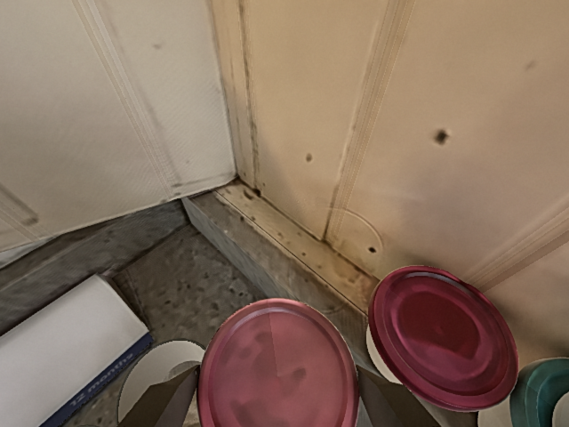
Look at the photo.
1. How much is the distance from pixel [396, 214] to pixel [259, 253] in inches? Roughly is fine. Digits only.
5
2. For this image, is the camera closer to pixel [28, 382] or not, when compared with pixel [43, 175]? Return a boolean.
false
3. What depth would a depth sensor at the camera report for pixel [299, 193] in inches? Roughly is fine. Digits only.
10
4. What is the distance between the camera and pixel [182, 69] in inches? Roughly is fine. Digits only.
8
